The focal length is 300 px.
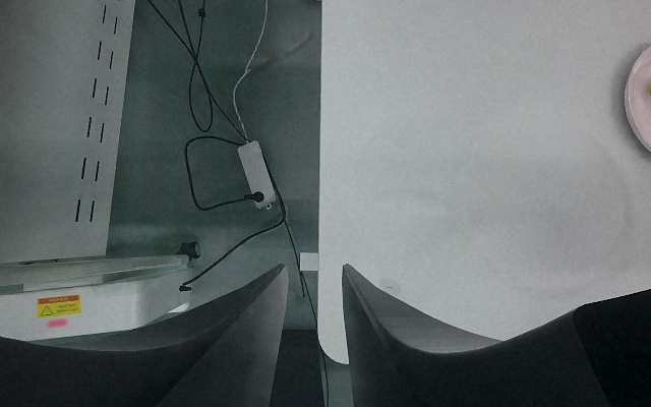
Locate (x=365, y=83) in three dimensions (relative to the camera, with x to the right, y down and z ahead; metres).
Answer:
(0.050, -0.149, 0.375)

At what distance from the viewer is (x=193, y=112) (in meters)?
1.129

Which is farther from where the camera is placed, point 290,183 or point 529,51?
point 290,183

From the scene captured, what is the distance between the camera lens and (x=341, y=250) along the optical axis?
0.346m

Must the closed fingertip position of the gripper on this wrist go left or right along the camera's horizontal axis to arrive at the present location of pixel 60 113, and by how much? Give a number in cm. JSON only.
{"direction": "left", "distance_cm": 51.2}

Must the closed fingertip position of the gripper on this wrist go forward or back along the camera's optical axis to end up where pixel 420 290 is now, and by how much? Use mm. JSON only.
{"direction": "forward", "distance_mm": 224}

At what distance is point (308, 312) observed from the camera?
1.061 m

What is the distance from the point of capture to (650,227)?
37.4 cm

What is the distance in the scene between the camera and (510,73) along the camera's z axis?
389 millimetres

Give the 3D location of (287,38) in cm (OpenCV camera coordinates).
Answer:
(-15.1, -65.6, 119.3)

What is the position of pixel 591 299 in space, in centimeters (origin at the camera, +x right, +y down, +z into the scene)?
(31.6, 11.4, 35.7)

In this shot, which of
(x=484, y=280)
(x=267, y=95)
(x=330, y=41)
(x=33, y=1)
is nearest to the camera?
(x=484, y=280)

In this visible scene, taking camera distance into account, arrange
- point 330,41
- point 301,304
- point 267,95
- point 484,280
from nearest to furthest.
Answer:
point 484,280, point 330,41, point 301,304, point 267,95

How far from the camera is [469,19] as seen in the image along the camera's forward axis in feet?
1.299

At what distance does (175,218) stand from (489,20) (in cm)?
105.5

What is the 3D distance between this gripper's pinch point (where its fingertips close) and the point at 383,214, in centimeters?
24.5

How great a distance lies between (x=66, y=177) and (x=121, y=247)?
20.79 inches

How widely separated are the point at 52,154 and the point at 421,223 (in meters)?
0.676

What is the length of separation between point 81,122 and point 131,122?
524 millimetres

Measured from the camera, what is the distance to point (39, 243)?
0.545m

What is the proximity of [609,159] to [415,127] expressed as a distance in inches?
9.98

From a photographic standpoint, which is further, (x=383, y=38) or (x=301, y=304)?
(x=301, y=304)

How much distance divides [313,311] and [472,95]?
882mm

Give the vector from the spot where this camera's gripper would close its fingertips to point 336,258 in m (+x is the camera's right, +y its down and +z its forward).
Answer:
(0.017, 0.036, 0.223)

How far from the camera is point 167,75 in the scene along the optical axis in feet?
3.745

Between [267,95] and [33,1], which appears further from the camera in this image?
[267,95]

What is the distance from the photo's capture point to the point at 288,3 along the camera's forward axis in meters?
1.213
